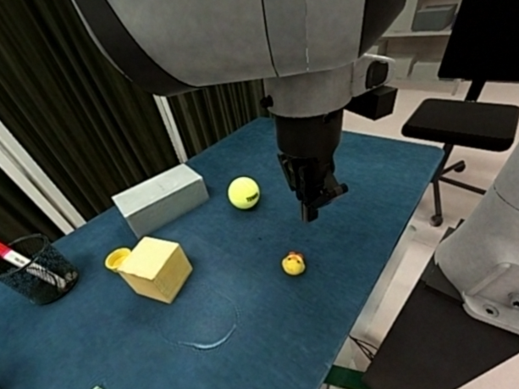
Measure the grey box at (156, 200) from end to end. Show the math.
Actual size ≈ 17.7 cm
Opposite edges: (125, 218), (200, 176)
Apparent size = √((200 − 125)² + (218 − 176)²) = 86 px
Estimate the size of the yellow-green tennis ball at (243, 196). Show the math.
Actual size ≈ 6.3 cm
Opposite edges: (243, 177), (243, 208)
Apparent size = 208 − 177 = 31 px
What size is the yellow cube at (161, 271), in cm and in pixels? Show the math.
Actual size ≈ 10.0 cm
Opposite edges: (134, 248), (180, 288)
Apparent size = √((180 − 134)² + (288 − 248)²) = 61 px
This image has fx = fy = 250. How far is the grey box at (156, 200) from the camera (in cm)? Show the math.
Distance from the camera = focal length × actual size / apparent size = 250 × 17.7 / 86 = 51.5 cm
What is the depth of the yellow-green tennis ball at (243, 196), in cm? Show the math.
Distance from the camera = focal length × actual size / apparent size = 250 × 6.3 / 31 = 50.8 cm
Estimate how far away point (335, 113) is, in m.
0.244
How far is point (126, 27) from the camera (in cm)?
12.7
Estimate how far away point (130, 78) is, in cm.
15.1
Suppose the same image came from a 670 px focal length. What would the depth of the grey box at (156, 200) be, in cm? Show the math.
Distance from the camera = focal length × actual size / apparent size = 670 × 17.7 / 86 = 137.9 cm
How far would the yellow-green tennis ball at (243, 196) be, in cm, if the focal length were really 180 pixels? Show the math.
Distance from the camera = focal length × actual size / apparent size = 180 × 6.3 / 31 = 36.6 cm
